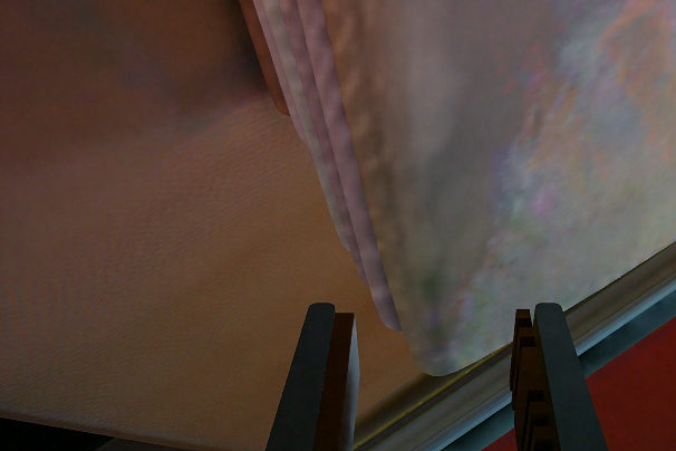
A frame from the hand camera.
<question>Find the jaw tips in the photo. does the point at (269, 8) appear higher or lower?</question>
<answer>higher</answer>
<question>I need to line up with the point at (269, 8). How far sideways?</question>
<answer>3.0cm to the left</answer>
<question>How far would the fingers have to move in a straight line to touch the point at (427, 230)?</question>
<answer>approximately 3.0cm</answer>
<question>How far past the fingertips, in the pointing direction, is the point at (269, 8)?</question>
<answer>approximately 4.6cm</answer>
